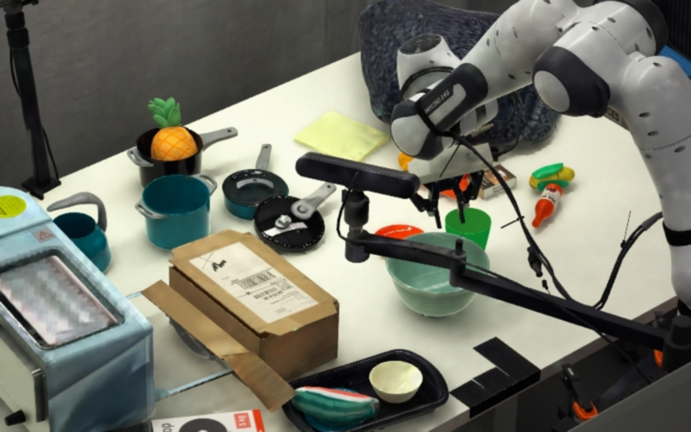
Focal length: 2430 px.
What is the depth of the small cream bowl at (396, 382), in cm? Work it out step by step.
True size ≈ 7.9 cm
Edges: (370, 382), (421, 382)
Size in pixels = 421 − 370 = 51 px
Distance = focal length × true size / size in pixels = 2430 × 7.9 / 51 = 376.4 cm
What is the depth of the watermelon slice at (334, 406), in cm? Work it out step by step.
True size ≈ 5.4 cm
Edges: (332, 424), (337, 389)
Size in pixels = √((337 − 332)² + (424 − 389)²) = 35 px
Distance = focal length × true size / size in pixels = 2430 × 5.4 / 35 = 374.9 cm
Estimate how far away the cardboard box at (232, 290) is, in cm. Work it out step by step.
True size ≈ 29.3 cm
Edges: (182, 244), (316, 368)
Size in pixels = √((316 − 182)² + (368 − 244)²) = 183 px
Distance = focal length × true size / size in pixels = 2430 × 29.3 / 183 = 389.1 cm
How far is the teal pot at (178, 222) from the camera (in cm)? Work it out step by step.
True size ≈ 12.0 cm
Edges: (144, 222), (211, 195)
Size in pixels = √((211 − 144)² + (222 − 195)²) = 72 px
Distance = focal length × true size / size in pixels = 2430 × 12.0 / 72 = 405.0 cm
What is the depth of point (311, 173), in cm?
338.5
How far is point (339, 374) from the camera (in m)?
3.779
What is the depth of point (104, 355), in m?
3.551
